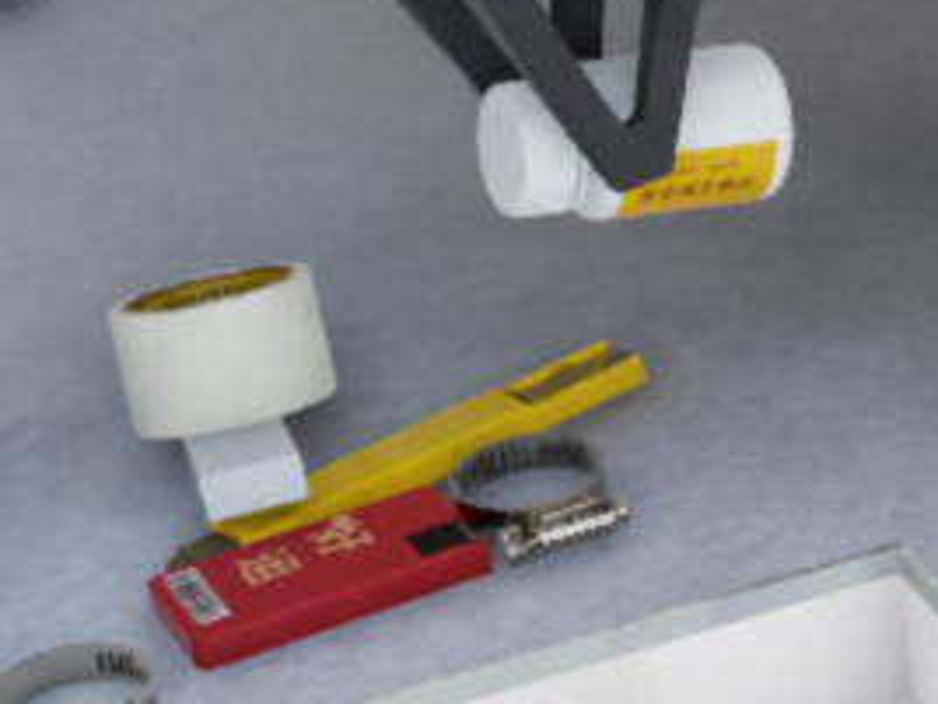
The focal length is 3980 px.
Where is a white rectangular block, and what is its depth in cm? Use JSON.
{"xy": [225, 471], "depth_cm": 88.9}
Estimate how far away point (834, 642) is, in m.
0.804
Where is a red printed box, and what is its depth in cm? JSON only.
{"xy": [250, 583], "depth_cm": 87.2}
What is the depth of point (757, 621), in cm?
79.5
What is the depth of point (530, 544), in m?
0.881
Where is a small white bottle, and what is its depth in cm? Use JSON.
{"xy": [722, 141], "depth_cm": 87.9}
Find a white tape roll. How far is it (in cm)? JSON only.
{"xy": [166, 341], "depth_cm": 92.5}
